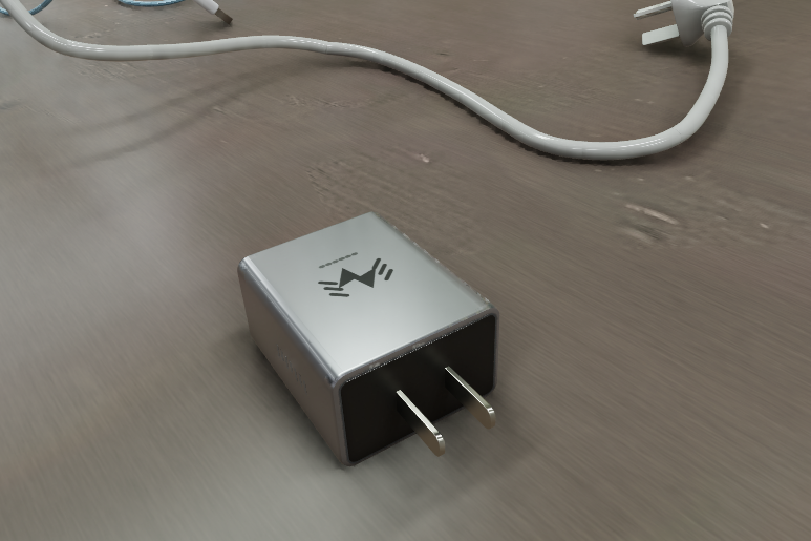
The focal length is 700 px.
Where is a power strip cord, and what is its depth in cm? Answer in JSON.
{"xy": [46, 38], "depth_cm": 28.9}
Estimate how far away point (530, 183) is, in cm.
25.2
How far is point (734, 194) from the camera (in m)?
0.235
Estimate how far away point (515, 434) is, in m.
0.157
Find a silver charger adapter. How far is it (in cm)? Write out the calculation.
Pixel: (370, 295)
Edges: (281, 378), (491, 302)
Size in pixels = √((491 − 281)² + (378 − 302)²) = 223 px
Physical size ≈ 5.3 cm
Distance = focal length × physical size / size in pixels = 700 × 5.3 / 223 = 16.6 cm
